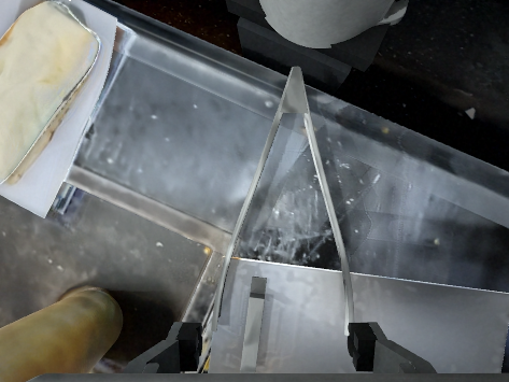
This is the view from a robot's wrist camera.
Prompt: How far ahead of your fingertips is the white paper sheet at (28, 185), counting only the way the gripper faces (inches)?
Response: 7.4 inches

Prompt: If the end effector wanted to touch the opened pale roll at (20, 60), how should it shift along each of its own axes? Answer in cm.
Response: 25.5 centimetres to the left, 17.8 centimetres up and 19.5 centimetres forward

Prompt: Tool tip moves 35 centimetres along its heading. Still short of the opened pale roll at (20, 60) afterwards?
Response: no

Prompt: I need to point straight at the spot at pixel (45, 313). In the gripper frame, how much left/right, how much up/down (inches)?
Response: 8.0 inches to the left and 2.2 inches down

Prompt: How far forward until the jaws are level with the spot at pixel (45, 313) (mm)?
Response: 108 millimetres

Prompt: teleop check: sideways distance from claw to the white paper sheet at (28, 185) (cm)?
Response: 26.2 centimetres to the left

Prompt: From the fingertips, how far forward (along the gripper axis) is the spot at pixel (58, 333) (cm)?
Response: 8.8 centimetres

